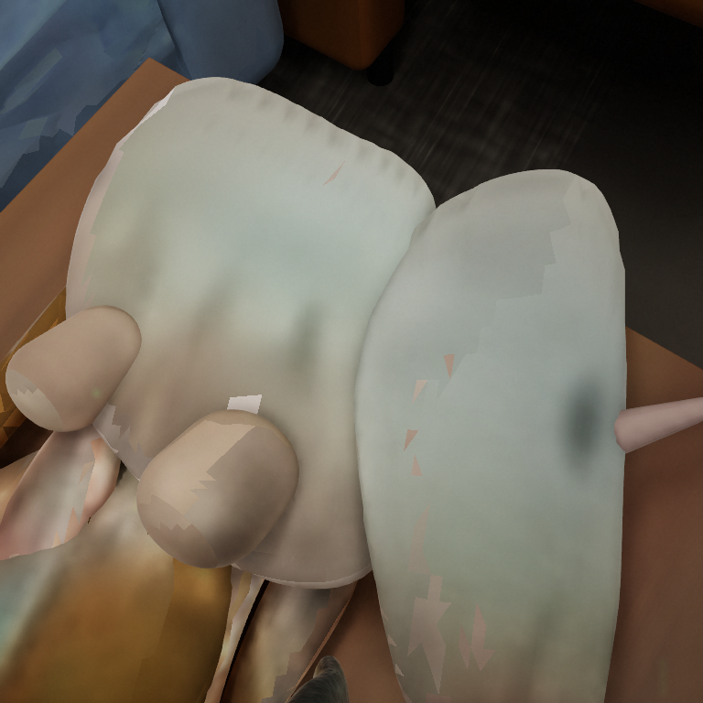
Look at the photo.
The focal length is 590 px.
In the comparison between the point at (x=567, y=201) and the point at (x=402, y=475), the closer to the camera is the point at (x=402, y=475).
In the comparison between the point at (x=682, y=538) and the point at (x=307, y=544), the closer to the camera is the point at (x=307, y=544).
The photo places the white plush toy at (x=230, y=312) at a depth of 0.19 meters.
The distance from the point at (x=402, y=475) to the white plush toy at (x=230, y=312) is 0.08 meters.
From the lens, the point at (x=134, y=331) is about 0.19 meters away.
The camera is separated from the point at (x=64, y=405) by 0.18 meters.
